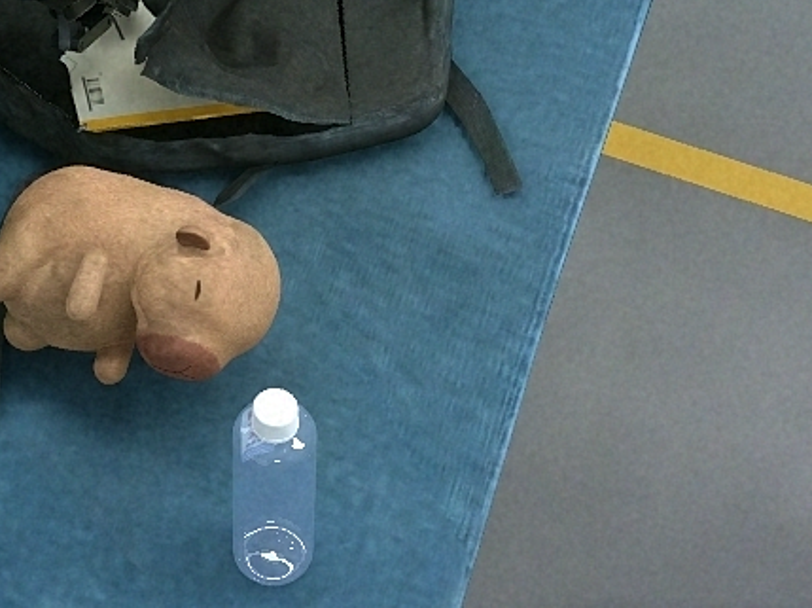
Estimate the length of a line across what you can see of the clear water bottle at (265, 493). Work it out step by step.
Physical size ≈ 5.7 cm
Edge pixels: (232, 493), (315, 493)
Size in the image = 315 − 232 = 83 px
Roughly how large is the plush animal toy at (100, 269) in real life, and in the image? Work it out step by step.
Physical size ≈ 20.4 cm
Edge pixels: (0, 229), (262, 335)
Size in the image = √((262 − 0)² + (335 − 229)²) = 283 px
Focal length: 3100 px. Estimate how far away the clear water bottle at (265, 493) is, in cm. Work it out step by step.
Depth = focal length × physical size ÷ size in the image = 3100 × 5.7 ÷ 83 = 212.9 cm
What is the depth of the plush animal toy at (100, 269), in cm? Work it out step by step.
Depth = focal length × physical size ÷ size in the image = 3100 × 20.4 ÷ 283 = 223.5 cm
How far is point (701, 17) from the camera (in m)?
3.519
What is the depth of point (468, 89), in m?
2.443
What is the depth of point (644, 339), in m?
3.259
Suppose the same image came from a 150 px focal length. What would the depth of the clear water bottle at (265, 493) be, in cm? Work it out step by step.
Depth = focal length × physical size ÷ size in the image = 150 × 5.7 ÷ 83 = 10.3 cm
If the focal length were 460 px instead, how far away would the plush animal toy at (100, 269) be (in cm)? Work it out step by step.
Depth = focal length × physical size ÷ size in the image = 460 × 20.4 ÷ 283 = 33.2 cm
